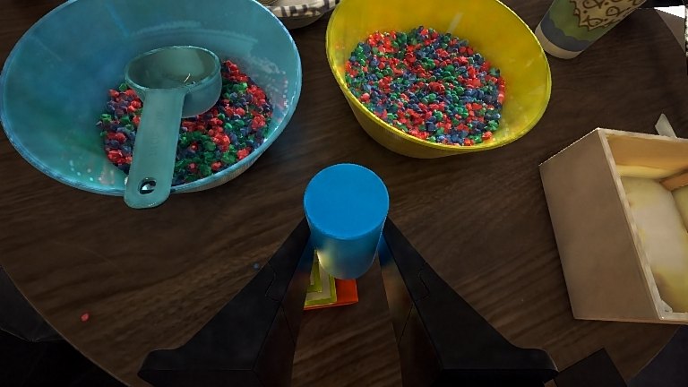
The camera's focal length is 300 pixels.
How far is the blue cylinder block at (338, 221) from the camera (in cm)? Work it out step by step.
Physical span ≈ 2.5 cm
Opposite edges: (308, 221), (384, 221)
Apparent span = 384 - 308 = 76 px
Depth = focal length * physical span / apparent span = 300 * 2.5 / 76 = 9.9 cm
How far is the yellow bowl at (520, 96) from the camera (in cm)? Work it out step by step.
Physical span ≈ 16.6 cm
Opposite edges: (336, 79), (550, 79)
Apparent span = 550 - 336 = 214 px
Depth = focal length * physical span / apparent span = 300 * 16.6 / 214 = 23.3 cm
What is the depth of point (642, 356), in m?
0.23
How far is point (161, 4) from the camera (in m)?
0.23
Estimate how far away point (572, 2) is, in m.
0.30
